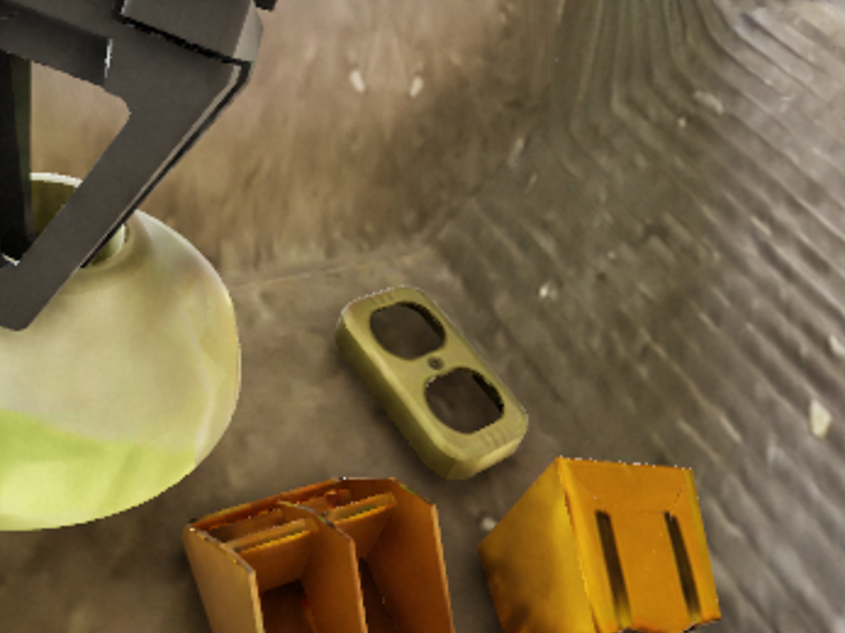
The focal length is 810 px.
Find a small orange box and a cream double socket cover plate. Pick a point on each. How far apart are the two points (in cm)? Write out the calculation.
Small orange box: at (653, 553), depth ≈ 25.6 cm
Cream double socket cover plate: at (400, 393), depth ≈ 31.0 cm
Difference in the image plane ≈ 9.2 cm
Depth difference = 31.0 - 25.6 = 5.4 cm
Total distance = sqrt(difference in the image plane^2 + depth difference^2) = sqrt(9.2^2 + 5.4^2) = 10.7 cm
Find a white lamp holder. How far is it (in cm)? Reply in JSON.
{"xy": [118, 437], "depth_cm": 19.3}
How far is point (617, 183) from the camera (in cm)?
40.2
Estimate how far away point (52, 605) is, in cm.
23.6
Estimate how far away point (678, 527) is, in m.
0.266
